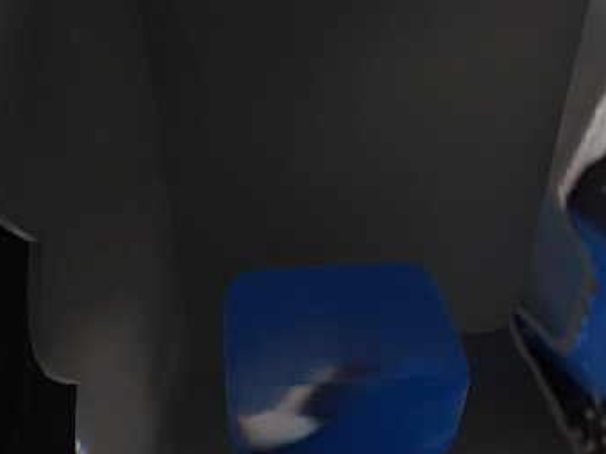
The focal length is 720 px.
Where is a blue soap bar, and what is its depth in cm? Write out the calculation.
Position in the image: (295, 363)
Edge pixels: (225, 372), (466, 359)
Apparent size = √((466 - 225)² + (372 - 359)²) = 241 px
Physical size ≈ 4.9 cm
Distance from the camera = focal length · physical size / apparent size = 720 · 4.9 / 241 = 14.6 cm
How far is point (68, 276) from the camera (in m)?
0.11
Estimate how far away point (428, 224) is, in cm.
16.8
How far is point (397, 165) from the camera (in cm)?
15.7
